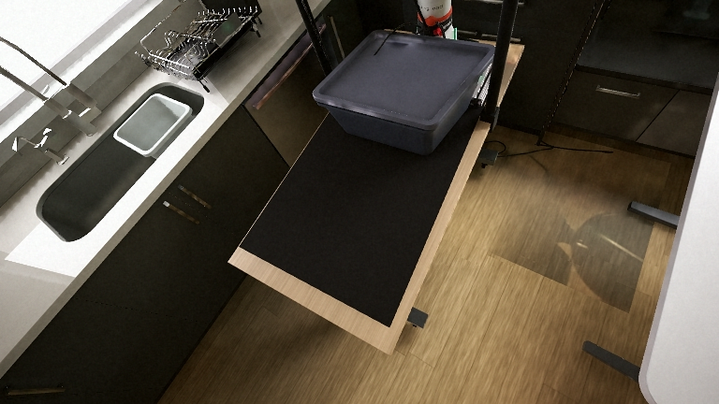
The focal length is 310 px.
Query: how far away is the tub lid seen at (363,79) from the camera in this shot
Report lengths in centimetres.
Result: 103.3 cm
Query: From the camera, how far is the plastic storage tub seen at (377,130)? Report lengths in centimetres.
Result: 105.2 cm
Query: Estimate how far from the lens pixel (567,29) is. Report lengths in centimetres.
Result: 125.9 cm
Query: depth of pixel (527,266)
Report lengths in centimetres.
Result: 157.5 cm
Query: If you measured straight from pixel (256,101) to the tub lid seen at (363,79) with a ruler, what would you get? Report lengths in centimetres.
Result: 57.3 cm
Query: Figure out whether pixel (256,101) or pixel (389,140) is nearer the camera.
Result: pixel (389,140)
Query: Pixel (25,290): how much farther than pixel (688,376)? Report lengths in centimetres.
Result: 34.4 cm
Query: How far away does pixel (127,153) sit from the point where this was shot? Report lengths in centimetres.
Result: 147.0 cm
